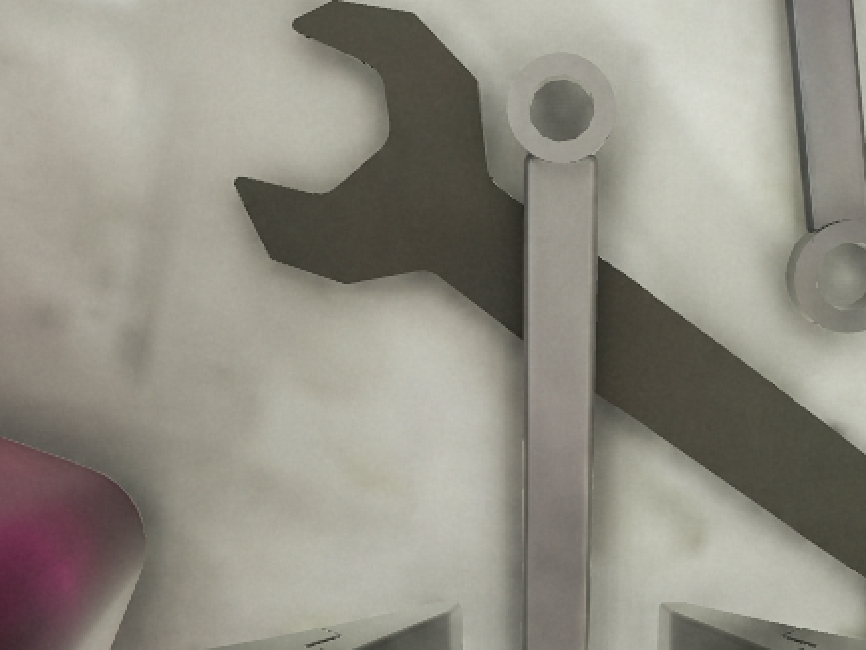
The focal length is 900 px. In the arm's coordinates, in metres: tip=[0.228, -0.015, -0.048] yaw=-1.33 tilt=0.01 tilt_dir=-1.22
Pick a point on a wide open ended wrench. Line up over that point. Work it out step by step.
Wide open ended wrench: pixel (735, 422)
Going straight down, the gripper lands at: (559, 604)
Error right in the image ≈ 0.029 m
Error up in the image ≈ 0.029 m
Image right, in the arm's axes = (cos(yaw), sin(yaw)) = (cos(-1.33), sin(-1.33)) = (0.238, -0.971)
Image up, in the arm's axes = (-sin(yaw), cos(yaw)) = (0.971, 0.238)
Move = error right × image right + error up × image up = 0.029 × (0.238, -0.971) + 0.029 × (0.971, 0.238) = (0.035, -0.021) m
New position = tip + move = (0.228, -0.015) + (0.035, -0.021) = (0.263, -0.036) m
Length of the move = √(0.035² + (-0.021)²) = 0.041 m
Lined up before moving (within 0.02 m)? 0.041 ≥ 0.02, so no
